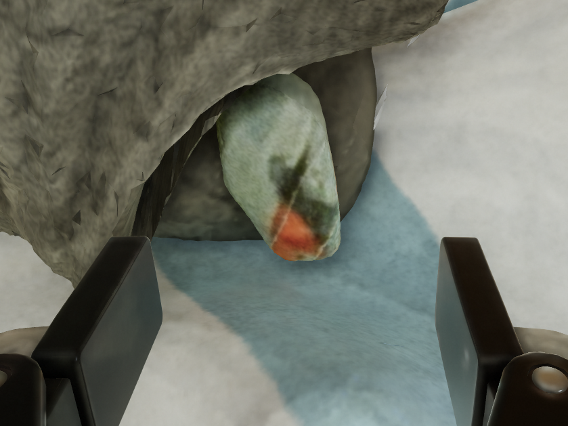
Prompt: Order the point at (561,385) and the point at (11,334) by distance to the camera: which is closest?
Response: The point at (561,385)

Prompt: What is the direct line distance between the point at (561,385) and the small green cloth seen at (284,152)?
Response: Approx. 12.0cm

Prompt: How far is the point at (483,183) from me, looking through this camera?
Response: Approx. 18.2cm

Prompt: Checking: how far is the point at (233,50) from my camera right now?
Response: Approx. 15.7cm

